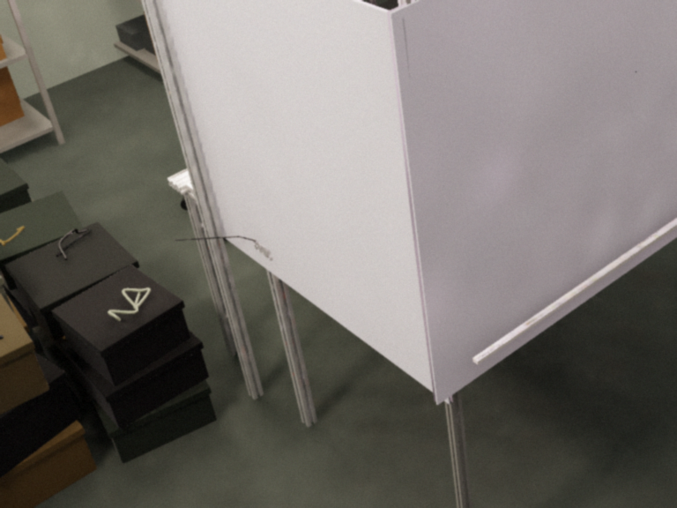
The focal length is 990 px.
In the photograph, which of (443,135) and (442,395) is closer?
(443,135)

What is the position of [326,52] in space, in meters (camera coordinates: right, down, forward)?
(-0.025, -0.424, 2.086)

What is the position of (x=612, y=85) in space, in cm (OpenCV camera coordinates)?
(63.3, -39.0, 228.8)

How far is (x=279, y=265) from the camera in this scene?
2.864 meters

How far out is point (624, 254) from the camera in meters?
2.615

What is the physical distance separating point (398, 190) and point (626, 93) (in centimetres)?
64.0

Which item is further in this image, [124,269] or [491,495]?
[124,269]

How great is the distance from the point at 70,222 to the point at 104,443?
2.890 ft

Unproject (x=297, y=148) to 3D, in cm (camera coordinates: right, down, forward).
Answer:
(-10.0, -25.7, 241.2)

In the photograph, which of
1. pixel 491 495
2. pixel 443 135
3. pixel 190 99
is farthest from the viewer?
pixel 491 495

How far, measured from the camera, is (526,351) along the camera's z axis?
3478mm

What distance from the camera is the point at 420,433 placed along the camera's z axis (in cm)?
324.0

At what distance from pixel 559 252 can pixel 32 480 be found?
1848 millimetres

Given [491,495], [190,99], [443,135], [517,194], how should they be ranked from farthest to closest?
1. [491,495]
2. [190,99]
3. [517,194]
4. [443,135]

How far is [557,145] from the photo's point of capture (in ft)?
7.386

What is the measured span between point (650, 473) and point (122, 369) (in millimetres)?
1655

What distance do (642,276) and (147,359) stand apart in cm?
184.8

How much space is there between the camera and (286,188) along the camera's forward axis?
257.5 centimetres

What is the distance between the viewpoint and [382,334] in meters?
2.526

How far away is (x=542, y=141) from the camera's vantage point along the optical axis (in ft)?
7.259

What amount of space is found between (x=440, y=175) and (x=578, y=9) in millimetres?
471

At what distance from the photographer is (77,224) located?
3.765 meters

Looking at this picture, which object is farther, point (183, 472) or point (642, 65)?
point (183, 472)
